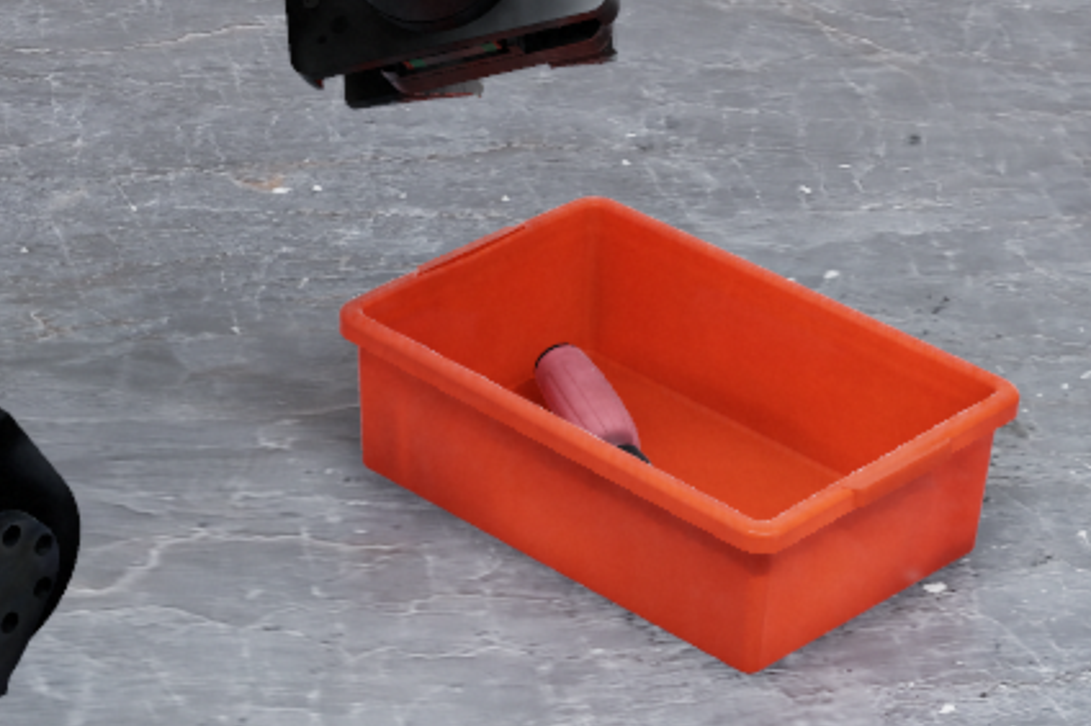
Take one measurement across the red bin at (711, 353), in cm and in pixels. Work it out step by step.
Physical size ≈ 21.9 cm
Edge pixels: (368, 291), (951, 561)
Size in the image = √((951 - 368)² + (561 - 291)²) = 642 px
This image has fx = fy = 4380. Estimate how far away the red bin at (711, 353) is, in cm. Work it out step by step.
Depth = focal length × physical size / size in the image = 4380 × 21.9 / 642 = 149.4 cm
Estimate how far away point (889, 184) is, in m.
1.721
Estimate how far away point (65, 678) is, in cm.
141.3
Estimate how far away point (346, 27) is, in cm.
134.2
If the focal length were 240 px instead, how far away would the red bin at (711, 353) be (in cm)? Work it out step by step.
Depth = focal length × physical size / size in the image = 240 × 21.9 / 642 = 8.2 cm
